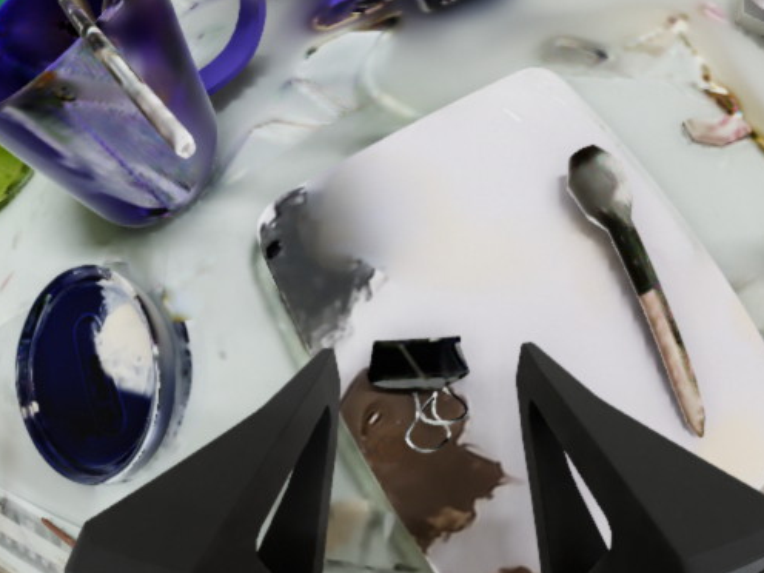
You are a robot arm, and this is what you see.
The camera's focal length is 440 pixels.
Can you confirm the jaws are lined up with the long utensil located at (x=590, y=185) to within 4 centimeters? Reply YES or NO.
NO.
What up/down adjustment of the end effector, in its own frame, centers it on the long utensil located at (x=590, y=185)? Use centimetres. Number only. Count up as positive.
+3.2
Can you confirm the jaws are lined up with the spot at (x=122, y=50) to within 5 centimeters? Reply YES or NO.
NO.
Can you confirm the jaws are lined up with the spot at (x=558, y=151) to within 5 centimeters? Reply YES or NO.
NO.
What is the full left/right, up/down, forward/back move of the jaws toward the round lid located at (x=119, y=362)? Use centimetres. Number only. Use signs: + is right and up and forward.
(-11.7, -2.8, +1.8)
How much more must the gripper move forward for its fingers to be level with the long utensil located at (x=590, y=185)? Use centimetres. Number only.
4.6
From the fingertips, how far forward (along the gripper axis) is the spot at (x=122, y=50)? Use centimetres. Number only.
2.8
